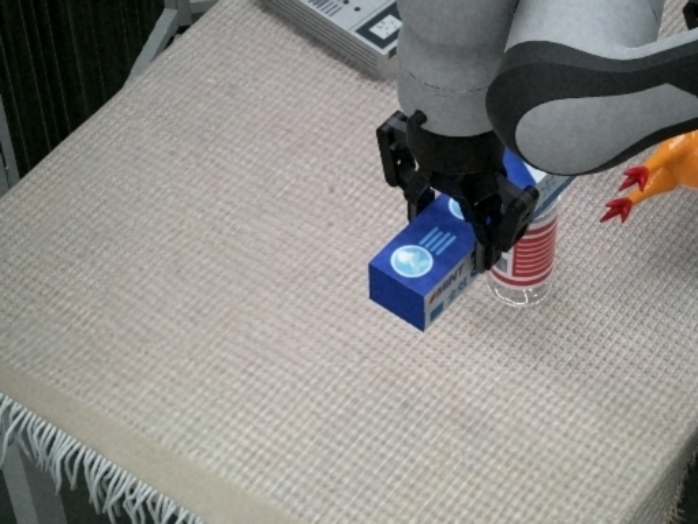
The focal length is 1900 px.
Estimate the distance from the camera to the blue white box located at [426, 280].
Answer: approximately 1.44 m
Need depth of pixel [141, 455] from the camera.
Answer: approximately 1.72 m
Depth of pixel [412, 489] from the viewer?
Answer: approximately 1.68 m
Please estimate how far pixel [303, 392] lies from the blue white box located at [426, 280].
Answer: approximately 0.35 m
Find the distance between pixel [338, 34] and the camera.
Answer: approximately 2.02 m
